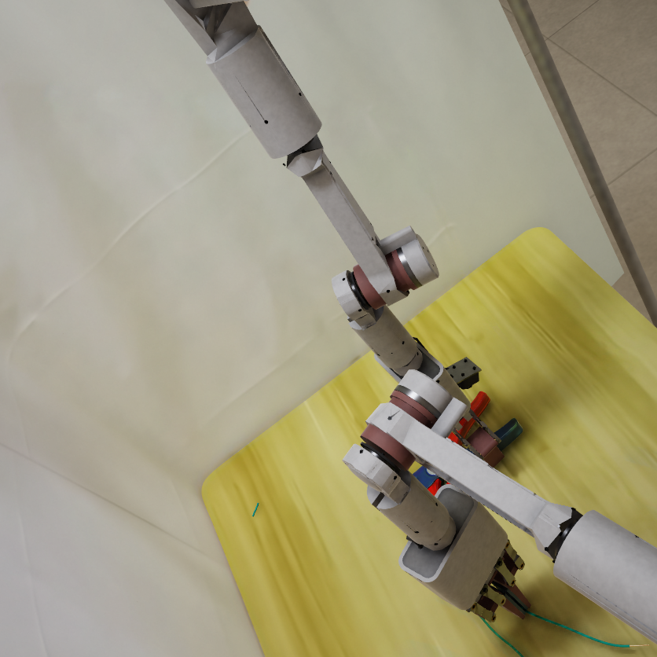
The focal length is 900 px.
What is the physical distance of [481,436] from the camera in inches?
38.92

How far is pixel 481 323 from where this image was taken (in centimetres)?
117.1

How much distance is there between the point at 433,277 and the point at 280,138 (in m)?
0.194

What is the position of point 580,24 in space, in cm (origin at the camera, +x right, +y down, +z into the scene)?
(71.7, -86.4, 252.9)

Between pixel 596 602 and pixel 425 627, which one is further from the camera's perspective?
pixel 425 627

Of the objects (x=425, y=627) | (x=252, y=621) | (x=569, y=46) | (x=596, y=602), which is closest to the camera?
(x=596, y=602)

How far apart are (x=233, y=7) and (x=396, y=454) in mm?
371

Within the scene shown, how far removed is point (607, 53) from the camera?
2.410m

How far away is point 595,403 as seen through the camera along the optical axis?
1026 mm

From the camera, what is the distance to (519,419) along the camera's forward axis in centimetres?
106.5

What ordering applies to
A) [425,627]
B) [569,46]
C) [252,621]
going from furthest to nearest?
[569,46], [252,621], [425,627]

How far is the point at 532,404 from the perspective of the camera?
1067 mm

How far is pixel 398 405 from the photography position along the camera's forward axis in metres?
0.699

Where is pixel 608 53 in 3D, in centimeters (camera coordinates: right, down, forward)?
(75.9, -74.6, 240.9)

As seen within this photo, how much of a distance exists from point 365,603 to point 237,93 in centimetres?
60.8

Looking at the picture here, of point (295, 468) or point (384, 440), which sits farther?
point (295, 468)

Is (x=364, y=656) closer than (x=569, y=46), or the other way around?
(x=364, y=656)

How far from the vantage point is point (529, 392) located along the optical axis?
1078 millimetres

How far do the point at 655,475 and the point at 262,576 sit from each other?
1.606 feet

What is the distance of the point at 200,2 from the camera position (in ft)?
2.180

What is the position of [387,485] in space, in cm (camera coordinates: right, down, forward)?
(4.5, 12.0, 68.6)

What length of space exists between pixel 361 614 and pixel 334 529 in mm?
117

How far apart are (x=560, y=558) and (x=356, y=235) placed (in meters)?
0.333
